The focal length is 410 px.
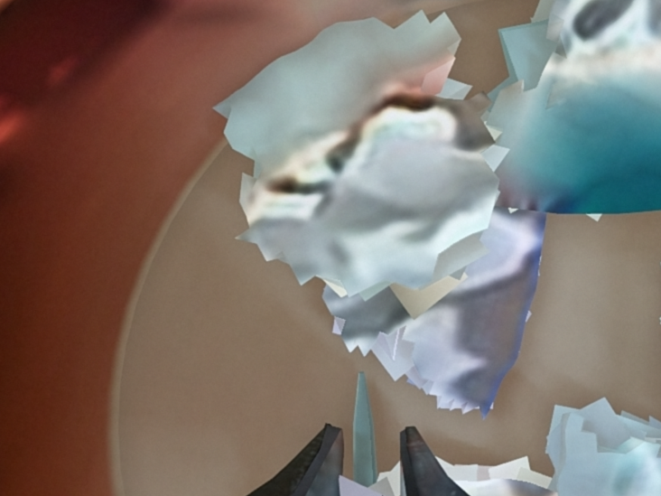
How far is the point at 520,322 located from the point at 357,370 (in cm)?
5.0

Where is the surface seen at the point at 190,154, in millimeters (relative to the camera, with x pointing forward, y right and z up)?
(112, -34, 23)

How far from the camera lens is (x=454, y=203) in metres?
0.085

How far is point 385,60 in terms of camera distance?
0.320ft

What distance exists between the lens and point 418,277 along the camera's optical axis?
0.082m

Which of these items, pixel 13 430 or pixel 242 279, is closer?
pixel 13 430

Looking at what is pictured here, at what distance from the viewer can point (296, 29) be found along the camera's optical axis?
0.314 feet

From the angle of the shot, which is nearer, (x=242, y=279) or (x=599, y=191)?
(x=599, y=191)

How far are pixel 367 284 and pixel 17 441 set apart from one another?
85 millimetres

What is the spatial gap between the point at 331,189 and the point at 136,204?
49 millimetres

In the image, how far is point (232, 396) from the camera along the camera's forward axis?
13.1 centimetres

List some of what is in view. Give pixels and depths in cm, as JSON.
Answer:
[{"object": "teal tapered rod", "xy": [362, 438], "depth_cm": 11.8}]

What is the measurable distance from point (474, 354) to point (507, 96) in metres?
0.066

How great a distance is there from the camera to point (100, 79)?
7.1 centimetres

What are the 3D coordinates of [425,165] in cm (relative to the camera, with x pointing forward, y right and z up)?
(8.8, 2.1, 1.8)

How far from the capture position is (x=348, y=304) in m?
0.112

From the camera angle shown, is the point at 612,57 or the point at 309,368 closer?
the point at 612,57

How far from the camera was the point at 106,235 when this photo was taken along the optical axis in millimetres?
103
